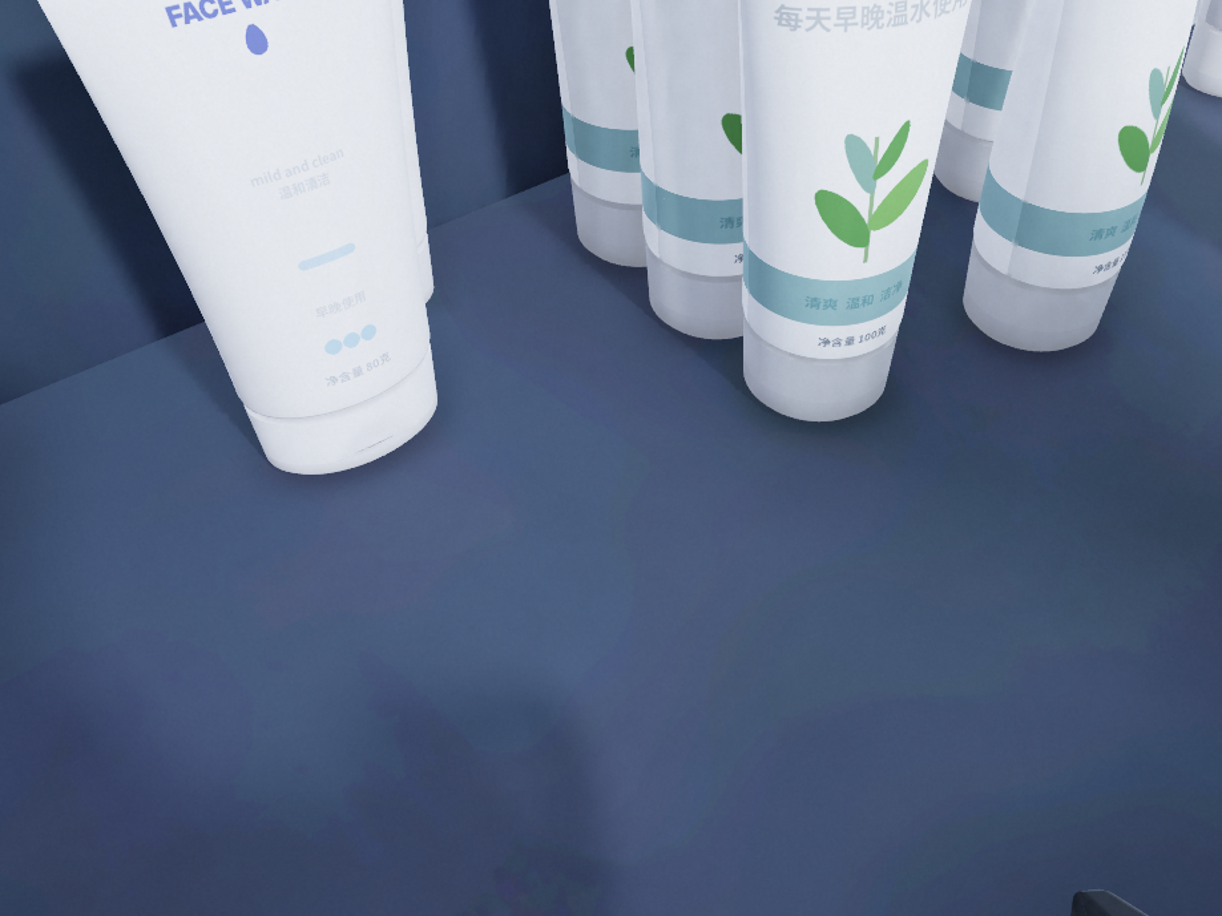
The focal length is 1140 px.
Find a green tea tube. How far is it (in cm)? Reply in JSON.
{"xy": [1095, 63], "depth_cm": 23.8}
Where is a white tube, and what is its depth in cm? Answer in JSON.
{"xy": [186, 84], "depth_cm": 19.8}
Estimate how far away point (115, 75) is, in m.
0.192
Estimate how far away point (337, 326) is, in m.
0.236
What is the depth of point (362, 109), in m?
0.219
